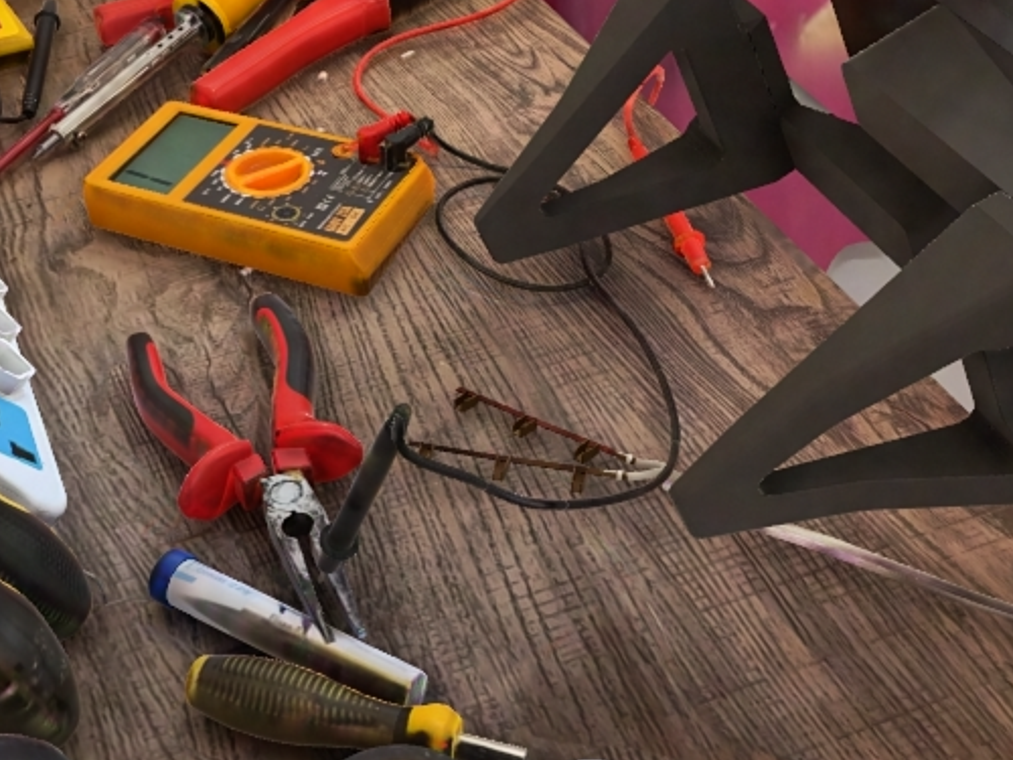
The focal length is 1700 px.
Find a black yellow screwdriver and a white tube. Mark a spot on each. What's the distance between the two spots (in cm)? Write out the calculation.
Black yellow screwdriver: pixel (35, 688), depth ≈ 45.5 cm
White tube: pixel (242, 623), depth ≈ 49.8 cm
Offset across the image ≈ 5.4 cm
Depth offset = 49.8 − 45.5 = 4.3 cm
Distance = √(offset across the image² + depth offset²) = √(5.4² + 4.3²) = 6.9 cm
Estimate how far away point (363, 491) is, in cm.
45.7
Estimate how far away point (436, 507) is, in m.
0.546
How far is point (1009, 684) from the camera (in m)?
0.471
